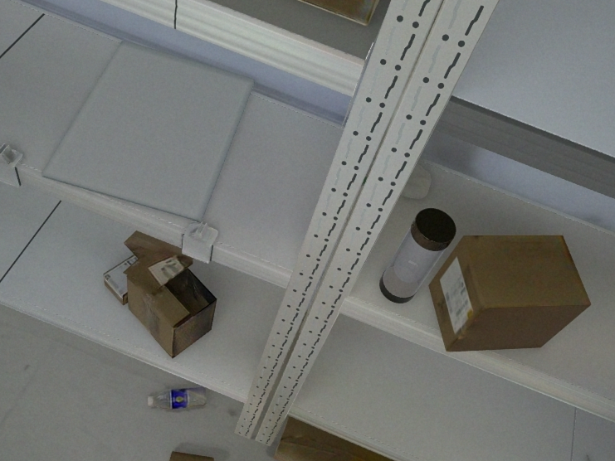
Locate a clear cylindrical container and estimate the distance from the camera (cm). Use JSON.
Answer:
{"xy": [409, 269], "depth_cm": 106.3}

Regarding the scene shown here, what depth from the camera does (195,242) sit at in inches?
44.86

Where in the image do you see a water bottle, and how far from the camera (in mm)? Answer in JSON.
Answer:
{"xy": [180, 395], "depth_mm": 1841}

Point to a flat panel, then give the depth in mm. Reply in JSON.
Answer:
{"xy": [168, 155], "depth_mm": 1231}

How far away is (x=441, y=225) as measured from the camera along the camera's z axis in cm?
101.1

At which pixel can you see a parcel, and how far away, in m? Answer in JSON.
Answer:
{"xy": [528, 273], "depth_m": 1.032}

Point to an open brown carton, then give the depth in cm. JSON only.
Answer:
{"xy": [182, 293], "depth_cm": 172.1}

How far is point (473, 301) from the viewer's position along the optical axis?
1017 mm

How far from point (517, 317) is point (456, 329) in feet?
0.328

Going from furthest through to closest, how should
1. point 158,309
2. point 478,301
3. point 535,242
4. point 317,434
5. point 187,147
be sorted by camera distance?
point 317,434
point 158,309
point 187,147
point 535,242
point 478,301

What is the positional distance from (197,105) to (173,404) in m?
0.919

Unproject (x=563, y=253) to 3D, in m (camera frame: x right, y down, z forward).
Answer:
(0.423, 0.038, 1.071)

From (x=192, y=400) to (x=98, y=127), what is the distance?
0.918 meters

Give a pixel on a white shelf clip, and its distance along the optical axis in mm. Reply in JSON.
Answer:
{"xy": [3, 170], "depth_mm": 1159}

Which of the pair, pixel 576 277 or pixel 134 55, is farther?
pixel 134 55

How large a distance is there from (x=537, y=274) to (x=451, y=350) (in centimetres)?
19.5

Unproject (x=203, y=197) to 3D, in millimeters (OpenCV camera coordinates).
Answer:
(-191, -60, 1192)

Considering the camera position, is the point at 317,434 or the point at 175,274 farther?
the point at 317,434

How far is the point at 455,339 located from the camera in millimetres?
1078

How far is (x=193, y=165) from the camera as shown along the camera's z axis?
1.230 m

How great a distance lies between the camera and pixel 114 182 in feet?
3.843

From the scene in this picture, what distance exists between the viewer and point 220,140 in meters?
1.278

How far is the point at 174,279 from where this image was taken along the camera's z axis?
1.709 meters
